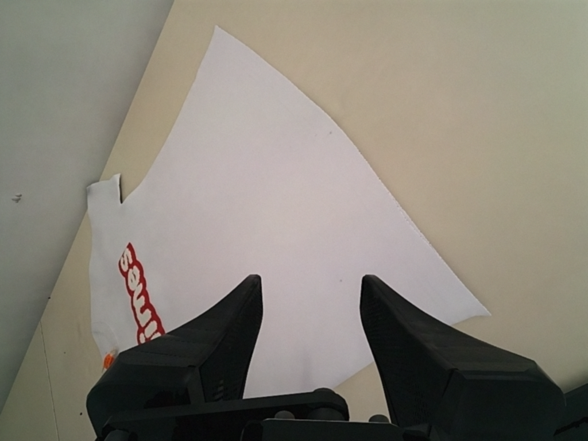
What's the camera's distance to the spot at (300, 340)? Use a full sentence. Relative to the camera, the spot at (300, 340) sits at a depth of 251mm.
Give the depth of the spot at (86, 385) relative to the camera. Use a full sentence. The spot at (86, 385) is at a depth of 550mm.
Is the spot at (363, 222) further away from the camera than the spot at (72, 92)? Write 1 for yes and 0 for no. 0
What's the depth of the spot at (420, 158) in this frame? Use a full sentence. The distance between the lens and the spot at (420, 158) is 201mm.
